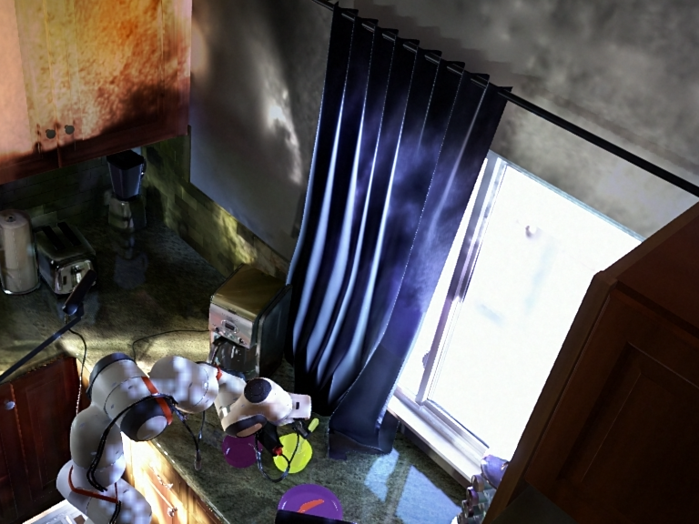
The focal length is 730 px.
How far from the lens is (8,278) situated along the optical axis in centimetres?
257.8

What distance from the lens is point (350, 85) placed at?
1.91 metres

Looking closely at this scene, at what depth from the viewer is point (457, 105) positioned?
168.8 centimetres

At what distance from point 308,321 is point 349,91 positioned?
2.701 feet

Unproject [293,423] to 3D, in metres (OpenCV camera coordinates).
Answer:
(-0.151, 0.438, 1.987)

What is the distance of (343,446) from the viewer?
2293mm

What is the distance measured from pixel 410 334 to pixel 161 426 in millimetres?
787

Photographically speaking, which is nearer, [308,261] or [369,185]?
[369,185]

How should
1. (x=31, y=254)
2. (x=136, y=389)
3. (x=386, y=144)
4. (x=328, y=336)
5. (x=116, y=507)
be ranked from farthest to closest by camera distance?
(x=31, y=254), (x=328, y=336), (x=386, y=144), (x=116, y=507), (x=136, y=389)

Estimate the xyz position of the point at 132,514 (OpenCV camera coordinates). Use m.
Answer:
(-0.494, 0.575, 1.677)

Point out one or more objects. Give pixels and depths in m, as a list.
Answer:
- silver coffee maker (234,314): 2.217 m
- paper towel roll (14,264): 2.540 m
- blender jug (126,190): 2.885 m
- dark curtain (417,148): 1.843 m

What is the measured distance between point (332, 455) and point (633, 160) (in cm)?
130.2

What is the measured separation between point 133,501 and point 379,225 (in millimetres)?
947

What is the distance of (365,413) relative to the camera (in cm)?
222.8

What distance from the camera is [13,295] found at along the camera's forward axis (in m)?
2.61

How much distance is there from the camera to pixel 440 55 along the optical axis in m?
1.70

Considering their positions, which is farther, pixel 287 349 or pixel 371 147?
pixel 287 349

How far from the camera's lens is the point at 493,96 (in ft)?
5.30
